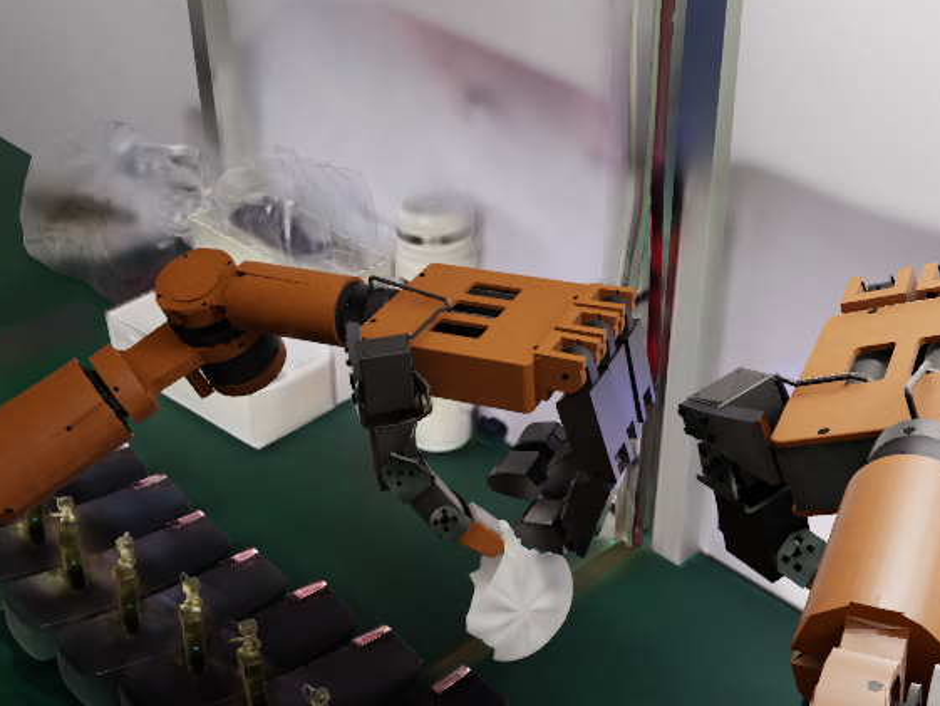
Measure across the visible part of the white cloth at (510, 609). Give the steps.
Physical span ≈ 7.4 cm
Edges: (490, 647), (541, 551)
Span in the image = sqrt((541 - 490)^2 + (647 - 551)^2) = 109 px
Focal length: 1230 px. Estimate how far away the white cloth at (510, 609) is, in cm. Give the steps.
Distance = focal length * physical span / span in the image = 1230 * 7.4 / 109 = 83.5 cm
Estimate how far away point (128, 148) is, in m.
1.582
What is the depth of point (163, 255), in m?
1.484
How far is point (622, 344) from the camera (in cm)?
80.1
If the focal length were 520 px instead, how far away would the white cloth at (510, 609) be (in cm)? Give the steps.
Distance = focal length * physical span / span in the image = 520 * 7.4 / 109 = 35.3 cm
